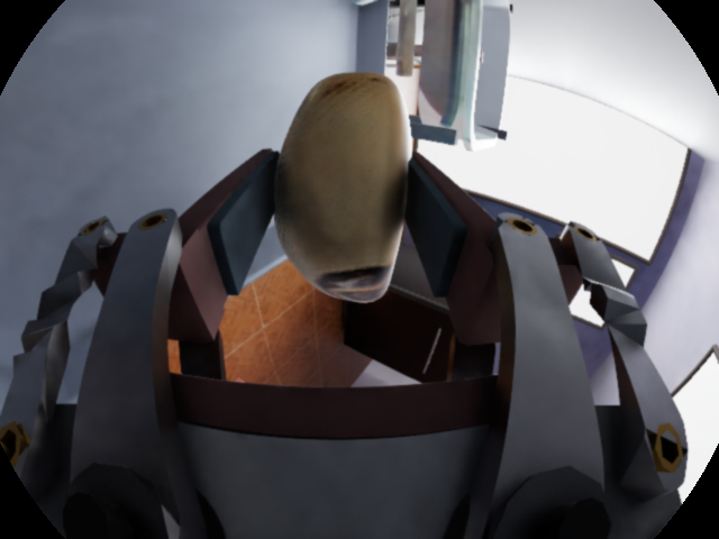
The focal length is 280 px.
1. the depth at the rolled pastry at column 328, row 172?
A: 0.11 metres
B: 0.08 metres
B: 0.08 metres
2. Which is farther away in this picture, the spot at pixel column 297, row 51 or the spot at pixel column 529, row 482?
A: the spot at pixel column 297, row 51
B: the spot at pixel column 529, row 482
A: the spot at pixel column 297, row 51
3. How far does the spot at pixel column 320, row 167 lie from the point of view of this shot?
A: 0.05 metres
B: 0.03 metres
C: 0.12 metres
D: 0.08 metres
D: 0.08 metres
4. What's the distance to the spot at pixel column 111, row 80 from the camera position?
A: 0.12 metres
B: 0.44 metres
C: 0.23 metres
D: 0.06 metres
D: 0.06 metres
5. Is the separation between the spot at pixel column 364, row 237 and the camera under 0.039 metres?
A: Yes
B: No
B: No
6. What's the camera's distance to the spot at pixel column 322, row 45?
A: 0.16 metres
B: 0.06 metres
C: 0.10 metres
A: 0.16 metres
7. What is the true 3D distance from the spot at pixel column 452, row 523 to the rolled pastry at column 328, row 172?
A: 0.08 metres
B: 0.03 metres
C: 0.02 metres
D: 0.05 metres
A: 0.08 metres
